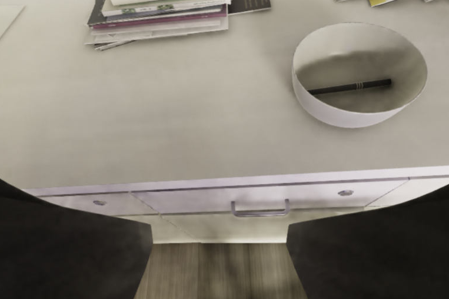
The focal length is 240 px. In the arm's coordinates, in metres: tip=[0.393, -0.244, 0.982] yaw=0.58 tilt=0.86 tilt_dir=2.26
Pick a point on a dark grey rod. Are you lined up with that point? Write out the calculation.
Dark grey rod: pixel (338, 89)
Going straight down, the gripper lands at: (245, 268)
Error right in the picture ~ 0.161 m
Error up in the picture ~ 0.234 m
Picture right, in the arm's axes = (cos(yaw), sin(yaw)) = (cos(0.58), sin(0.58)) = (0.836, 0.548)
Picture up, in the arm's axes = (-sin(yaw), cos(yaw)) = (-0.548, 0.836)
Move = error right * picture right + error up * picture up = 0.161 * (0.836, 0.548) + 0.234 * (-0.548, 0.836) = (0.006, 0.284) m
Goal = tip + move = (0.393, -0.244) + (0.006, 0.284) = (0.399, 0.040) m
Distance to move = sqrt(0.006**2 + 0.284**2) = 0.284 m
Lined up (within 0.02 m)? 0.284 >= 0.02, so no
